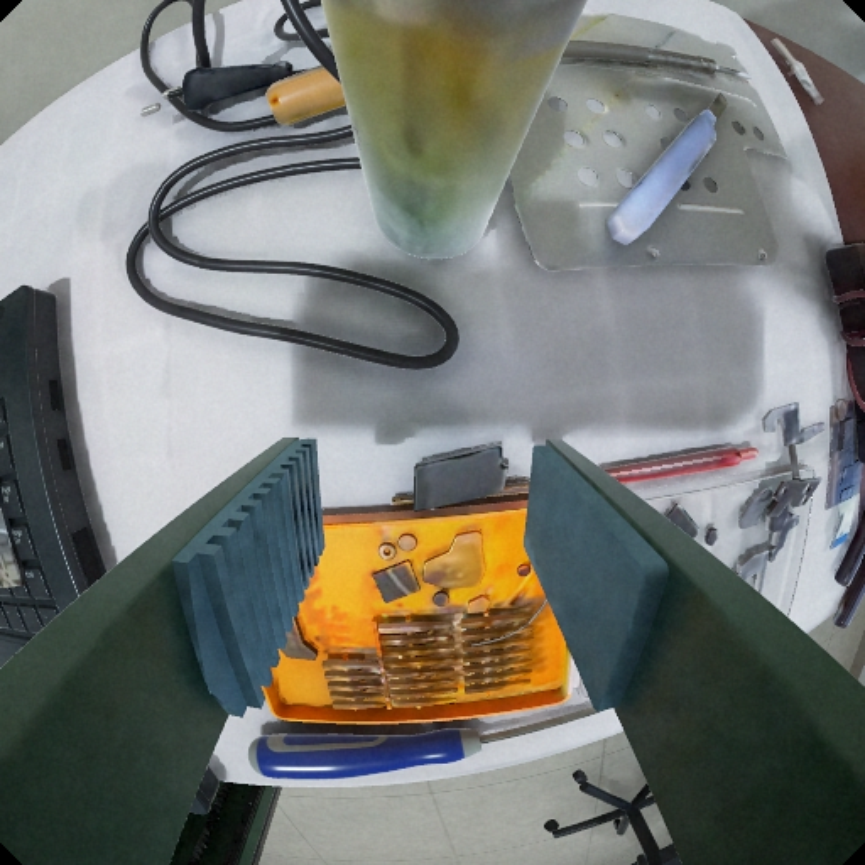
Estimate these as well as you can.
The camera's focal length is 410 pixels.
Input: How far away along the pointing direction is the black cord near (206, 318) from the gripper fingertips?
Output: 0.049 metres
Input: For the black cord near (206, 318), what's the left/right correction for the gripper?
Output: left by 0.071 metres
Input: How distant is the small dark grey box near (451, 475) from the gripper fingertips?
Output: 0.049 metres
Input: How much must you move, and which ways, to put your fingers on the blue handled screwdriver near (286, 762)?
Output: left by 0.059 metres, down by 0.133 metres and forward by 0.014 metres
Input: I'm trying to aim at the point at (617, 81) — tell me the sideways and up/down shift.
Output: right by 0.084 metres and up by 0.150 metres
